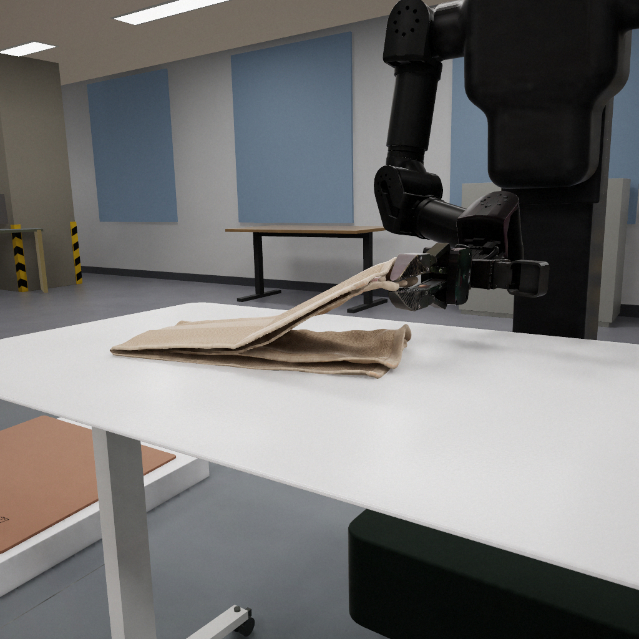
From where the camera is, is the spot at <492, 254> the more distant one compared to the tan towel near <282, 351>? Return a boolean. true
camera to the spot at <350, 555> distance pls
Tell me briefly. About 48.0 in.
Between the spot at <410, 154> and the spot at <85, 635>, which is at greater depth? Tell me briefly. The spot at <85, 635> is further away.
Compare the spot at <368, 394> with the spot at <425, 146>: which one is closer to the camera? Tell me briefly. The spot at <368, 394> is nearer.
